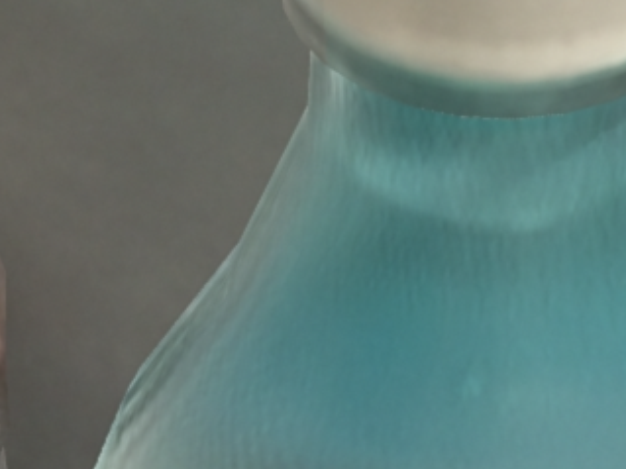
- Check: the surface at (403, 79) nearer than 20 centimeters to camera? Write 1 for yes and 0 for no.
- 1
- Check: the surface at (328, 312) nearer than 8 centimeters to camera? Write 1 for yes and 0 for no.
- 0
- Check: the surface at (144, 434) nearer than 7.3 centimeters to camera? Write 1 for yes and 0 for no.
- 0
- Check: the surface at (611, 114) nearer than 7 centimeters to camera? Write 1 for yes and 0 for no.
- 0
